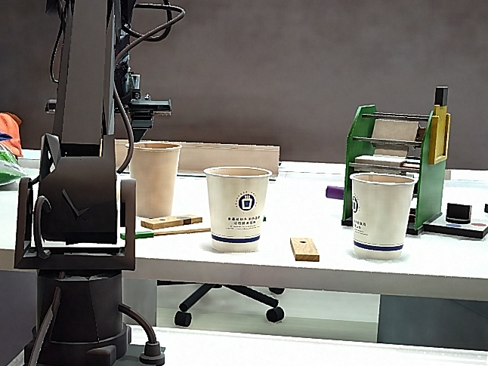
The estimated width of the white paper cup at (226, 195) is 6 centimeters.
Given the green rack at (383, 152) and the white paper cup at (226, 195), the farther one from the lens is the green rack.
Measured in 3D, the distance from the white paper cup at (226, 195) to the green rack at (383, 152) is 30 centimeters.
The range from the camera to the chair at (182, 316) is 272 centimeters.
